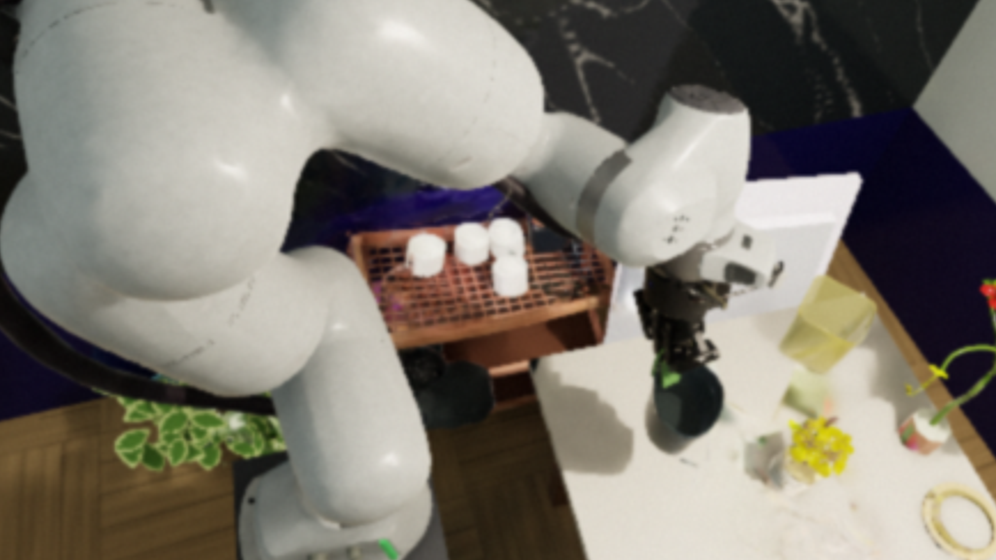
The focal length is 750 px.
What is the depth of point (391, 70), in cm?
37.0
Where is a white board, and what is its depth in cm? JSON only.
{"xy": [802, 191], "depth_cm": 111.7}
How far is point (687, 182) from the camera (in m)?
0.623
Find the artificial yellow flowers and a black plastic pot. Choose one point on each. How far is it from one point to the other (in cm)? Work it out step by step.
Artificial yellow flowers: at (797, 476), depth ≈ 95.3 cm
Black plastic pot: at (696, 411), depth ≈ 90.6 cm
Gap in the image plane ≈ 16.4 cm
Depth gap = 95.3 − 90.6 = 4.7 cm
Straight-line distance = √(gap in the image plane² + depth gap²) = √(16.4² + 4.7²) = 17.1 cm
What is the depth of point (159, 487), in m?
1.308
